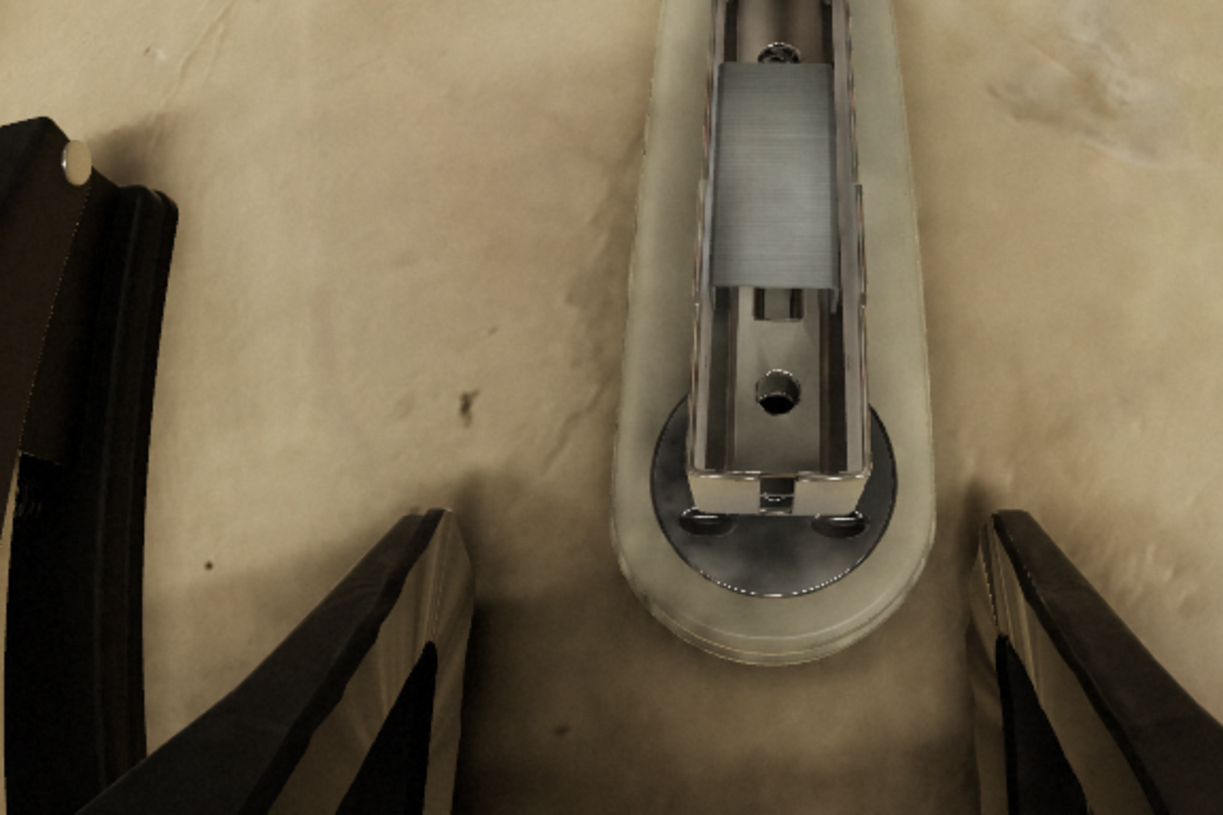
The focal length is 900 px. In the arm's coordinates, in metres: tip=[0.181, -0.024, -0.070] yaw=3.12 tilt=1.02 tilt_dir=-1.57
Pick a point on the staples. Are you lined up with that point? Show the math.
Staples: pixel (756, 206)
Where the gripper would land, going straight down: (713, 566)
Gap right in the image ~ 0.006 m
Gap up in the image ~ 0.032 m
Image right, in the arm's axes = (cos(yaw), sin(yaw)) = (cos(3.12), sin(3.12)) = (-1.000, 0.022)
Image up, in the arm's axes = (-sin(yaw), cos(yaw)) = (-0.022, -1.000)
Move = gap right * image right + gap up * image up = 0.006 * (-1.000, 0.022) + 0.032 * (-0.022, -1.000) = (-0.007, -0.032) m
Goal = tip + move = (0.181, -0.024) + (-0.007, -0.032) = (0.174, -0.056) m
Length of the move = sqrt((-0.007)**2 + (-0.032)**2) = 0.033 m
Lined up (within 0.02 m)? 0.033 >= 0.02, so no
